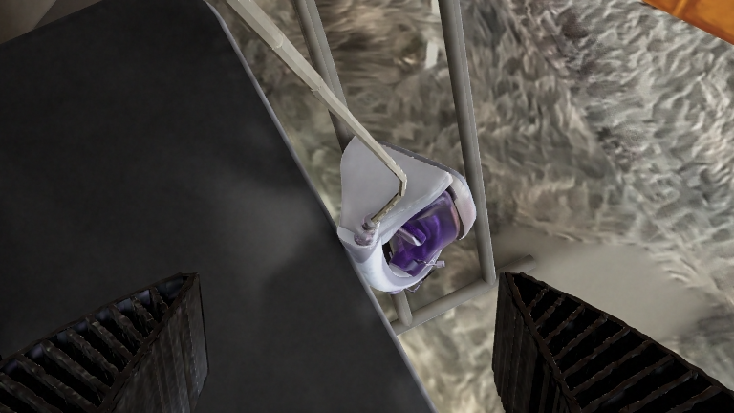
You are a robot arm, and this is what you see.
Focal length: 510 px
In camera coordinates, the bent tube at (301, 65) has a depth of 16.2 centimeters.
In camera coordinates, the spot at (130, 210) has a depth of 45.0 centimeters.
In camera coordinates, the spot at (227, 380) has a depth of 42.5 centimeters.
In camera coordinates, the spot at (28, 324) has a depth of 42.7 centimeters.
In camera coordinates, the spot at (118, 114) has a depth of 46.8 centimeters.
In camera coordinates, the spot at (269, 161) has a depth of 46.6 centimeters.
